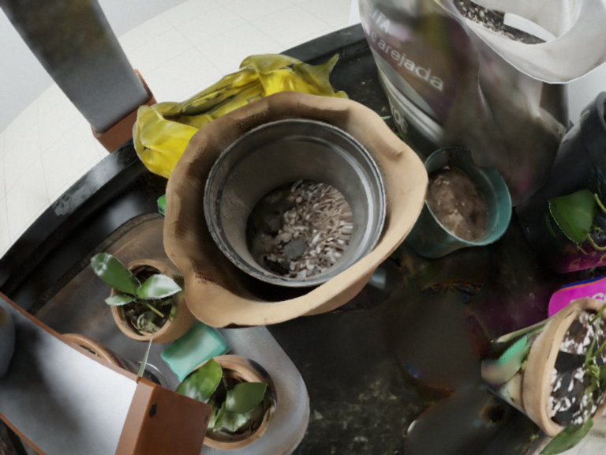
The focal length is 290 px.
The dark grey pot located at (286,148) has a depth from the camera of 20.5 centimeters.
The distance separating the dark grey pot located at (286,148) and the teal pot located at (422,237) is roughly 15.2 centimeters.
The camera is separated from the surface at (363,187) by 19.1 centimeters.
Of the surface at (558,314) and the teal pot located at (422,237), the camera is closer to the surface at (558,314).
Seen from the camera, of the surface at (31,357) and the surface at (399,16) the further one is the surface at (399,16).
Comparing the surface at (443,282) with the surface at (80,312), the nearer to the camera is the surface at (443,282).
